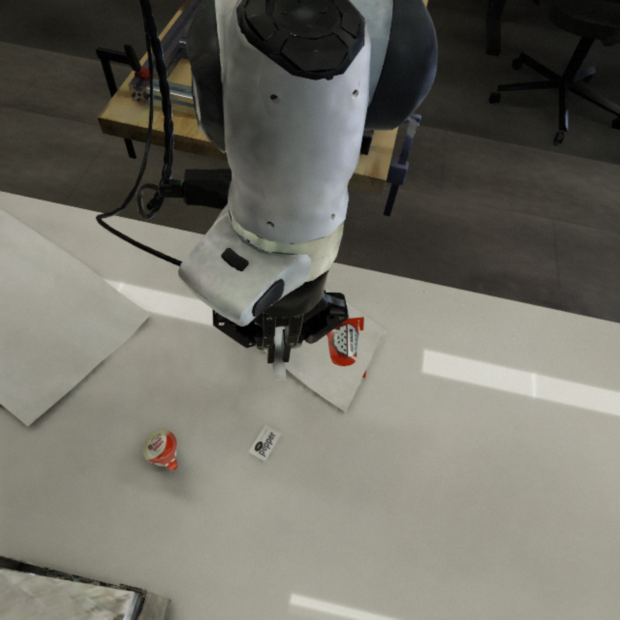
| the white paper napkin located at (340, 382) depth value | 58.4cm |
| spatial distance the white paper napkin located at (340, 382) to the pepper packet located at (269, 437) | 10.4cm |
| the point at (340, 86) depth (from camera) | 26.0cm |
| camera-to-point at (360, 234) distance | 188.0cm |
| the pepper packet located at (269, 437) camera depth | 54.3cm |
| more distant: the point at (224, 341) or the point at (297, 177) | the point at (224, 341) |
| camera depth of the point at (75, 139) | 203.9cm |
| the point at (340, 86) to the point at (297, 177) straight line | 5.6cm |
